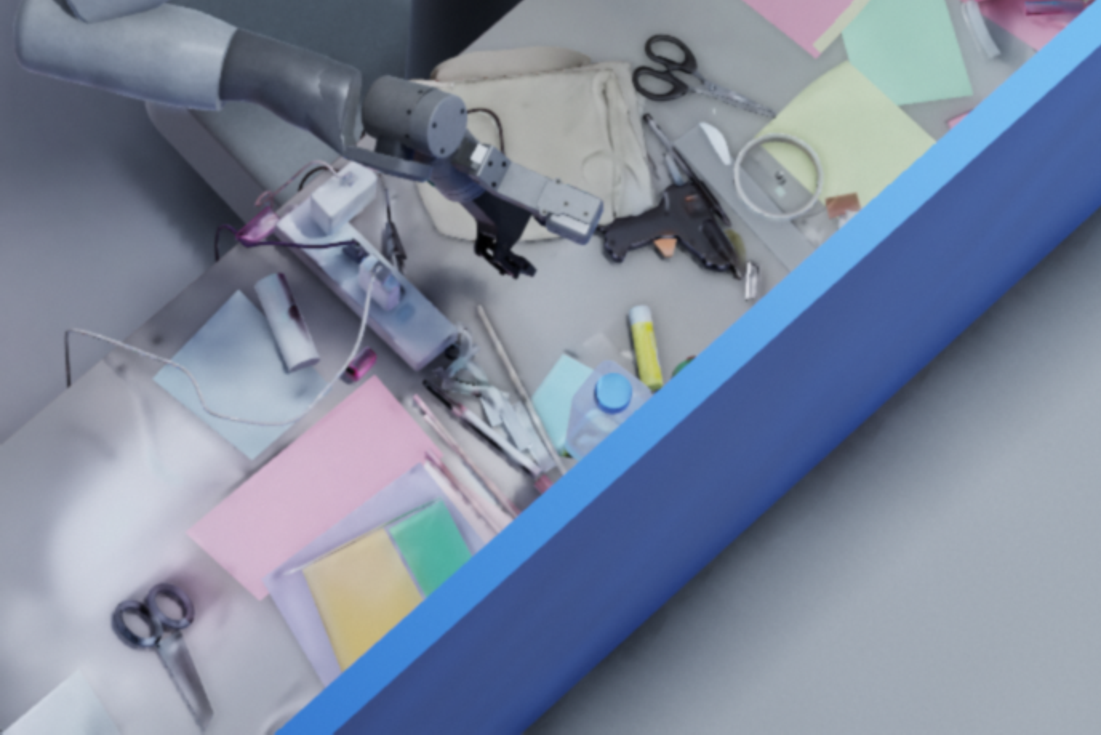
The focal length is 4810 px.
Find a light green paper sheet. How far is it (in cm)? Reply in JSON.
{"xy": [912, 55], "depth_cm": 470.5}
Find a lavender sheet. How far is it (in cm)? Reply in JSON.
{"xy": [314, 641], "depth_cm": 446.3}
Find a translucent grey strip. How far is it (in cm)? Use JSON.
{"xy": [776, 242], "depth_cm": 462.8}
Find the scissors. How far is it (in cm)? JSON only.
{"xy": [173, 654], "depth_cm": 444.7}
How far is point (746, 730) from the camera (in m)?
4.464
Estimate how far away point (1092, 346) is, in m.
4.616
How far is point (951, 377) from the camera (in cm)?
459.6
